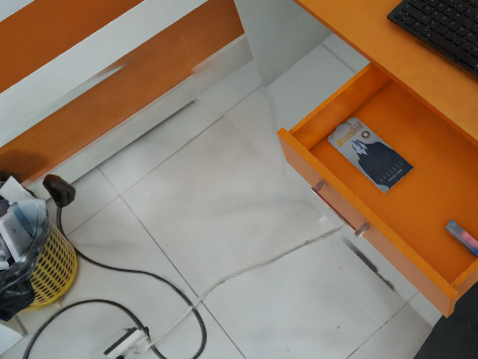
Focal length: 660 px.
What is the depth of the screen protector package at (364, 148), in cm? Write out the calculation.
Real size ~ 16.3 cm
Edges: (338, 125), (399, 180)
Size in pixels = sqrt((399 - 338)**2 + (180 - 125)**2) = 82 px
Distance from the camera = focal length * real size / size in pixels = 660 * 16.3 / 82 = 131.2 cm
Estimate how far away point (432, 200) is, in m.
1.18
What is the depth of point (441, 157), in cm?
121.5
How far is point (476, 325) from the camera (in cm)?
160.4
